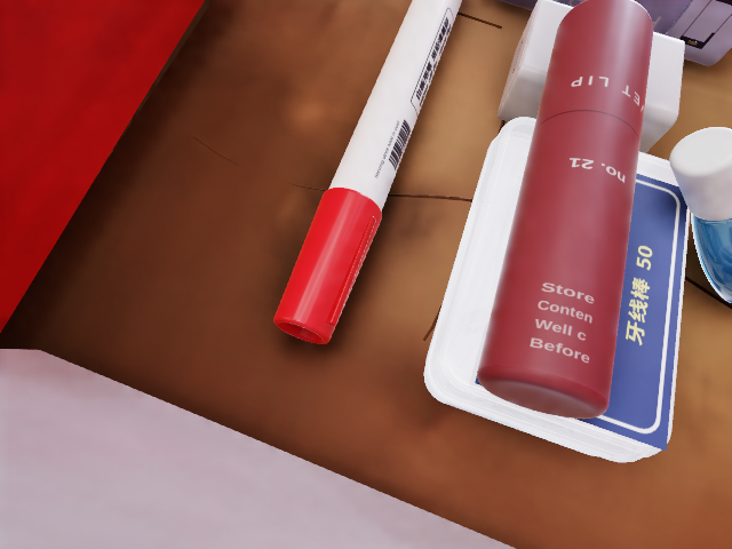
From the camera's point of view, how much farther is the surface at (407, 259) than the dark red cylinder tube at (586, 151)? Answer: 3.8 centimeters
Estimate the distance that separates the dark red cylinder tube at (586, 151) and the surface at (307, 339). Answer: 7.4 centimeters
I'm checking: the red white marker at (382, 152) further than 20 centimeters from the camera? Answer: No
How far is the surface at (503, 21) from where the picture was taken? Answer: 16.6 centimeters
What is the depth value of the surface at (164, 311)? Answer: 12.2 centimeters
